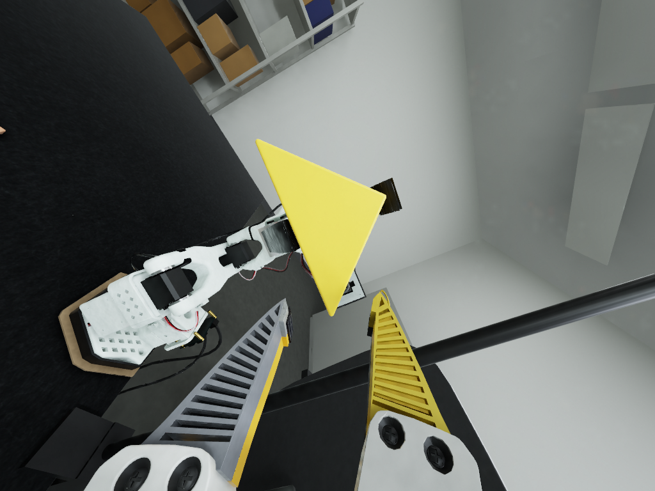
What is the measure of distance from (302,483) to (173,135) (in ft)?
2.744

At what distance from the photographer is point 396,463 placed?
44mm

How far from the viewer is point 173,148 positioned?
48.2 cm

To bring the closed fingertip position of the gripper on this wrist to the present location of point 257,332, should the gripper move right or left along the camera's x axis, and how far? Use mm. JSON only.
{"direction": "left", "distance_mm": 26}

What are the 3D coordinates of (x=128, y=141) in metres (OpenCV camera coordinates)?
(-0.369, -0.193, 0.379)

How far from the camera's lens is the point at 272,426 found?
0.546 meters

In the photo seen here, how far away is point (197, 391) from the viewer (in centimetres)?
6.0

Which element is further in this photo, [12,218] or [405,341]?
[12,218]

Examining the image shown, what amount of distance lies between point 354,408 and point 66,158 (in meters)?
0.671

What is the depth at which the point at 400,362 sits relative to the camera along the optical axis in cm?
6.7

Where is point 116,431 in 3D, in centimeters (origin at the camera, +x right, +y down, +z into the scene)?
(-22.0, 19.4, 21.2)

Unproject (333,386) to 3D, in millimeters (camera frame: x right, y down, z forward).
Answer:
(5, 107, 155)

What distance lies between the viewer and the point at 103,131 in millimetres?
342

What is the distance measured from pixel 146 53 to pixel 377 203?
82.0 centimetres

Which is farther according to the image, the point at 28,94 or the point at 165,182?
the point at 165,182

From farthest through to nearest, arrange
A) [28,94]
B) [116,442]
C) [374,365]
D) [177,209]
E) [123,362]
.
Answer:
1. [177,209]
2. [28,94]
3. [123,362]
4. [116,442]
5. [374,365]

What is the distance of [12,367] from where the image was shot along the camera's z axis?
0.179m

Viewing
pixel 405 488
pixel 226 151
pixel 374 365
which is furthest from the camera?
pixel 226 151

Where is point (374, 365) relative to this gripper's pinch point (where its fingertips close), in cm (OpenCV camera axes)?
(1.6, 0.7, -3.4)

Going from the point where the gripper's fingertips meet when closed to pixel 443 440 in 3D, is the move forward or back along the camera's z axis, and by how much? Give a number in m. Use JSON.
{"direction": "back", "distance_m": 0.052}

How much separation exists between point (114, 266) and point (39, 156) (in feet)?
0.509

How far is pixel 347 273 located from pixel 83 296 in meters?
0.318

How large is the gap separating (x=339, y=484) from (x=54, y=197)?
0.642 metres

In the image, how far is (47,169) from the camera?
0.254 meters

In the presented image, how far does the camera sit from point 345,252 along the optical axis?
103 millimetres

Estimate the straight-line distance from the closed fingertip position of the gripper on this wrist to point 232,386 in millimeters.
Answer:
49

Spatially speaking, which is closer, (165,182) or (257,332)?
(257,332)
